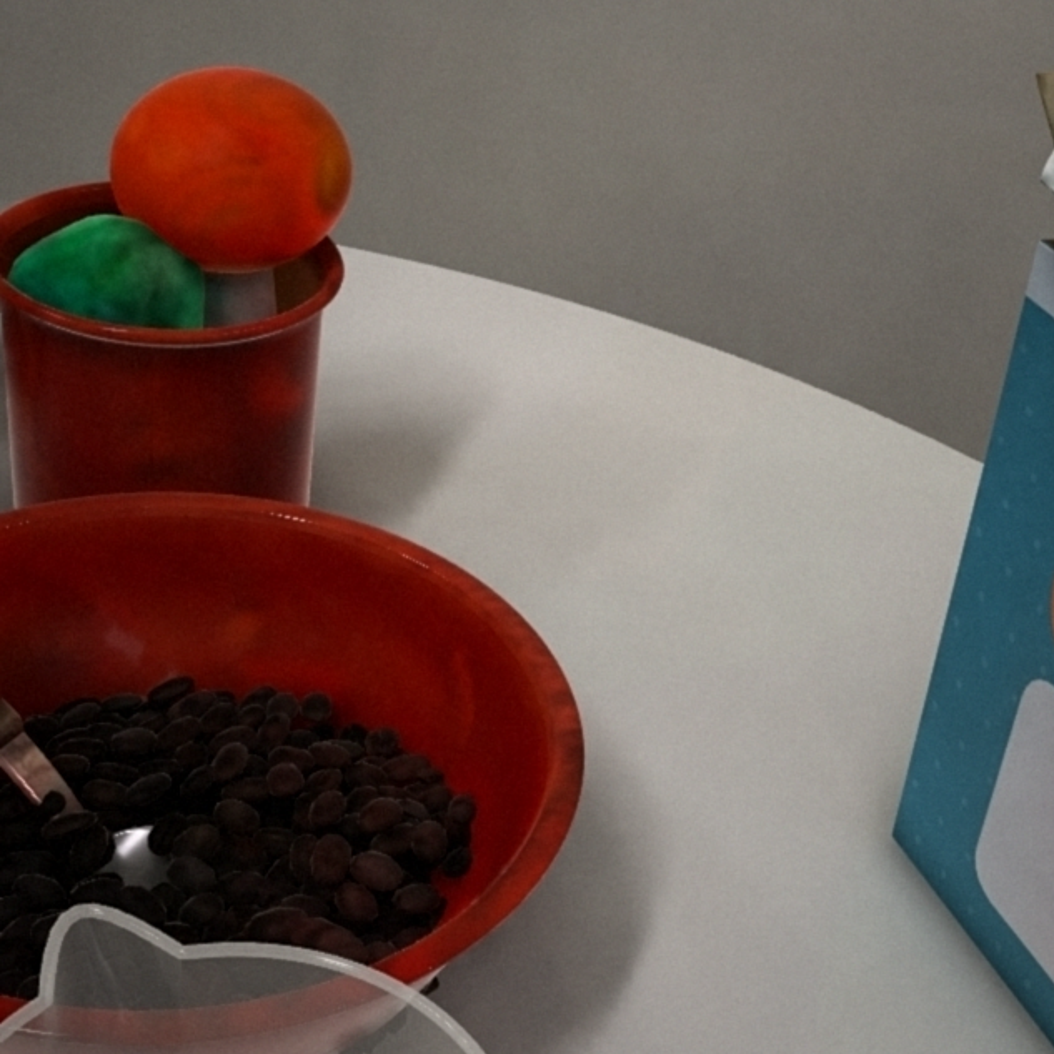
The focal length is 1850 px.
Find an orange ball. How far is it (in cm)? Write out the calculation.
Pixel: (198, 137)
Endpoints: (138, 101), (330, 231)
Span in pixels = √((330 − 138)² + (231 − 101)²) = 232 px
True span ≈ 5.6 cm
Distance from the camera = focal length × true span / span in pixels = 1850 × 5.6 / 232 = 44.7 cm
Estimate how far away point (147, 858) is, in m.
0.389
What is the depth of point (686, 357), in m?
0.643
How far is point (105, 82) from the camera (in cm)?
89.7
